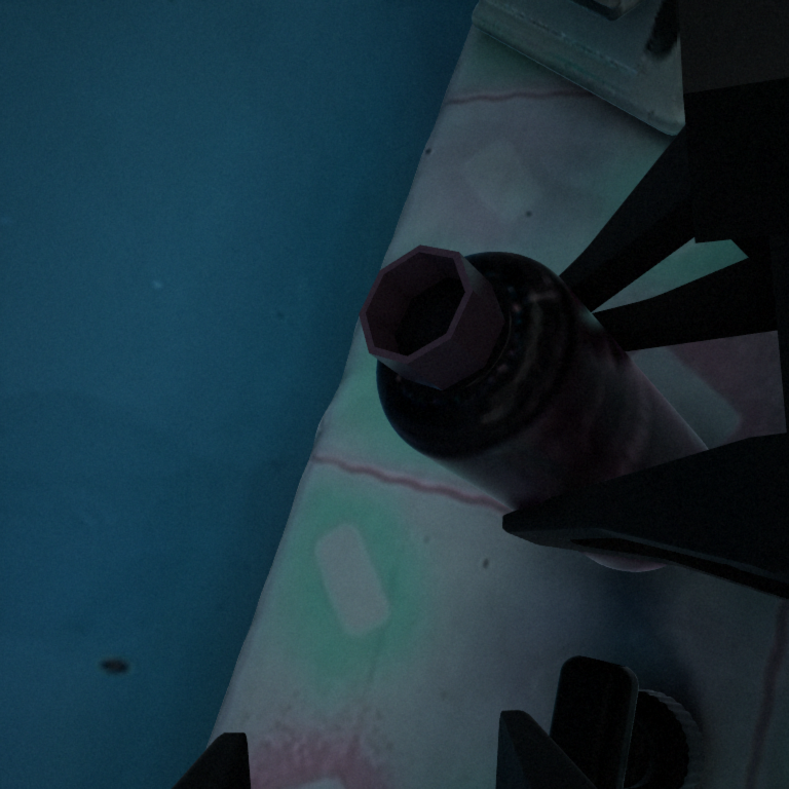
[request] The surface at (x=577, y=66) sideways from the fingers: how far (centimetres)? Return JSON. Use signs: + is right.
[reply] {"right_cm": 7}
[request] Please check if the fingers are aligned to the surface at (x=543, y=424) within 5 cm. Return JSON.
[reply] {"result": true}
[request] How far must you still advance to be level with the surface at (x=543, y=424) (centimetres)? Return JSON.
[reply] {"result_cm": 7}
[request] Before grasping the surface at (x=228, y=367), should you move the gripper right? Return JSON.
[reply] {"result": false}
